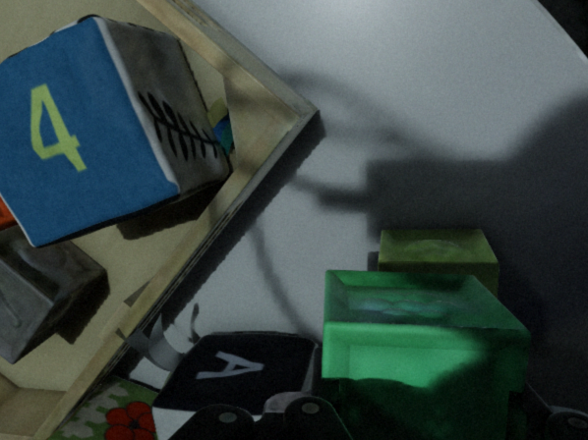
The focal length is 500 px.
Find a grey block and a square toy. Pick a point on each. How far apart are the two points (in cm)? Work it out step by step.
Grey block: at (1, 288), depth ≈ 27.9 cm
Square toy: at (77, 153), depth ≈ 21.0 cm
Gap in the image plane ≈ 9.6 cm
Depth gap = 27.9 - 21.0 = 6.9 cm
Straight-line distance = √(gap in the image plane² + depth gap²) = √(9.6² + 6.9²) = 11.8 cm
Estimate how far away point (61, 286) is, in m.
0.289
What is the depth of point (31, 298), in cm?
27.7
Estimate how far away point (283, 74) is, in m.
0.267
